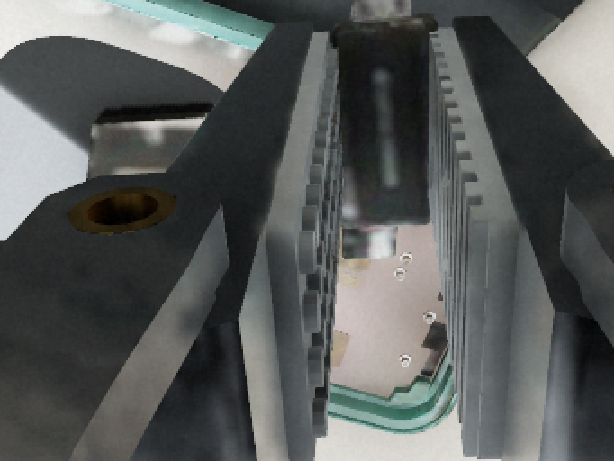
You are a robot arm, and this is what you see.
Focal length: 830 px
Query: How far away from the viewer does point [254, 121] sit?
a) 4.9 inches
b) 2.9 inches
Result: b
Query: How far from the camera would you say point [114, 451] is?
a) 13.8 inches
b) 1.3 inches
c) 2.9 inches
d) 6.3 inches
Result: b
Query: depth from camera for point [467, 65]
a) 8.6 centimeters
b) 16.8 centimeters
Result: a
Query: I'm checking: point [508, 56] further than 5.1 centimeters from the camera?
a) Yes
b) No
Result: a
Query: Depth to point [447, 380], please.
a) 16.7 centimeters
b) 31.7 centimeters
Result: a
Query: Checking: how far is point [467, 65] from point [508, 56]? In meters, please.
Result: 0.004 meters
